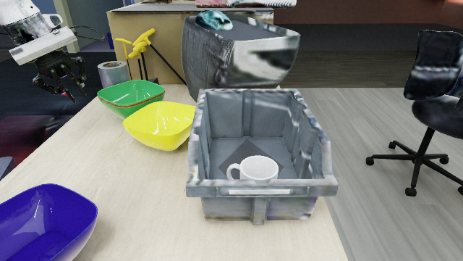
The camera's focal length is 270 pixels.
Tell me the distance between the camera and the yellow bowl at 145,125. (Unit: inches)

34 in

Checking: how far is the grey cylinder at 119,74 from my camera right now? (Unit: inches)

40 in

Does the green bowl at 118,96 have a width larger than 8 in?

No

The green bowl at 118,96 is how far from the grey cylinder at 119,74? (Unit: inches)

3 in

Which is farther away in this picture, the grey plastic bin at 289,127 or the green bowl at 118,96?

The green bowl

